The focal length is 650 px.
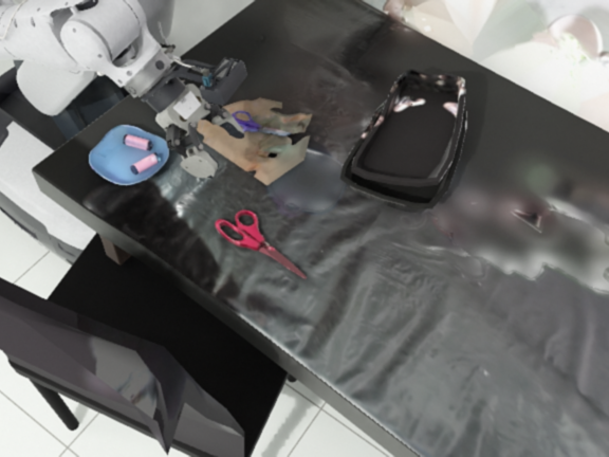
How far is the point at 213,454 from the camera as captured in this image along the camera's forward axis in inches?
46.59

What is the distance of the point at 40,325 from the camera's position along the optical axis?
2.475ft

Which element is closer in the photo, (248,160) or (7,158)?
(248,160)

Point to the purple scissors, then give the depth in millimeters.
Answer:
(250, 123), 1209 millimeters

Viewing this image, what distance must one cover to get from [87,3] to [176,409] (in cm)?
53.2

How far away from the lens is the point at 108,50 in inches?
33.96

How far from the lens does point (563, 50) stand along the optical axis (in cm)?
122.8

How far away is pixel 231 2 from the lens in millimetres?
1730

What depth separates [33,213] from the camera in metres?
1.632

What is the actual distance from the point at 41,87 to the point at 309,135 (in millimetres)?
734

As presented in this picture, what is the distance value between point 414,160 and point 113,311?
26.96 inches

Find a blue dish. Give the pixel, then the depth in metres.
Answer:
(107, 156), 1.152 metres

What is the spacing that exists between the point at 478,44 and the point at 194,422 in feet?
3.033

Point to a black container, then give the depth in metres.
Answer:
(420, 167), 1.102 metres

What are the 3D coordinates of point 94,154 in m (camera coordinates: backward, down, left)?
(-1.135, -0.129, 0.369)

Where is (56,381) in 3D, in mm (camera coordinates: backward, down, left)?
(-1231, 291, 473)

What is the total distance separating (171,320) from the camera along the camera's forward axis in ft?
4.360

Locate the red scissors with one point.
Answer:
(254, 233)

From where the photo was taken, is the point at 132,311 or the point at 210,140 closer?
the point at 210,140

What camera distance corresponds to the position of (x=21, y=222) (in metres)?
1.712

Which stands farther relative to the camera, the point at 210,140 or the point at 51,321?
the point at 210,140
